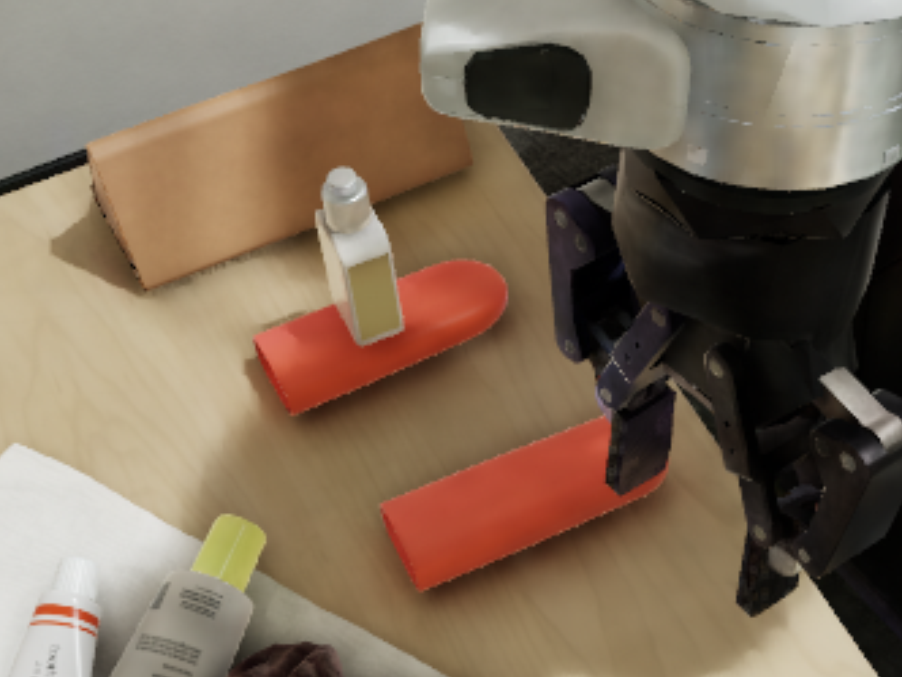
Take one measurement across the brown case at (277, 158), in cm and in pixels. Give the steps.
Real span ≈ 6.9 cm
Opposite edges: (249, 84), (305, 230)
Span in the image = √((305 - 249)² + (230 - 84)²) = 156 px
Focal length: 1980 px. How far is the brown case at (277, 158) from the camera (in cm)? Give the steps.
Depth = focal length × real span / span in the image = 1980 × 6.9 / 156 = 87.6 cm
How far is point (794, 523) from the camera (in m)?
0.58
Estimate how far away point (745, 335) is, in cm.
52.9
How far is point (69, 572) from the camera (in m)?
0.77
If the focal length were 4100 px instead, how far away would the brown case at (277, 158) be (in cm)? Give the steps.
Depth = focal length × real span / span in the image = 4100 × 6.9 / 156 = 181.3 cm
